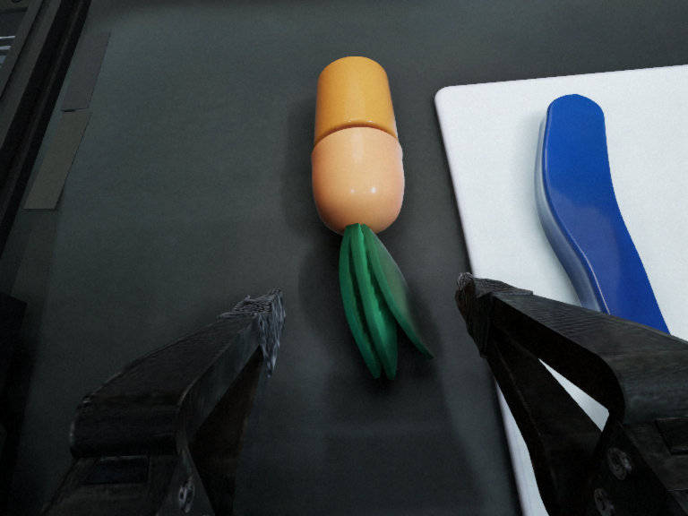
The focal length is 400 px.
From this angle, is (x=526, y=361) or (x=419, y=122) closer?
(x=526, y=361)

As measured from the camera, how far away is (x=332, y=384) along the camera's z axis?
0.514ft

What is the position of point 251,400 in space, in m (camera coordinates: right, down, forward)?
(-0.026, 0.040, 0.114)

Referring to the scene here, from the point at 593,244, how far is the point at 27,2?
37.1cm

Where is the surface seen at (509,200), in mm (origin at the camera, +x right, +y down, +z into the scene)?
(74, -26, 181)

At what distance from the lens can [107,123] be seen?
8.77 inches

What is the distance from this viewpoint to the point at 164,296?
0.177 meters

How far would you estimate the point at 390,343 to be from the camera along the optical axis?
15.1cm

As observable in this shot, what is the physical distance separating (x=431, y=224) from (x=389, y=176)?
40 mm

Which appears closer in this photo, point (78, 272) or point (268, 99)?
point (78, 272)

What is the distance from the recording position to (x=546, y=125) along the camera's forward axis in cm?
17.9

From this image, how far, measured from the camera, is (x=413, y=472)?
14.2cm

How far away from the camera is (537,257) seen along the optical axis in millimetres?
169

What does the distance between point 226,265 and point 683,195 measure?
0.204 metres

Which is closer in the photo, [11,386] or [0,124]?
[11,386]

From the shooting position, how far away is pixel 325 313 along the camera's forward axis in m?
0.169

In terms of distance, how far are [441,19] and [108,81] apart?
20.1cm
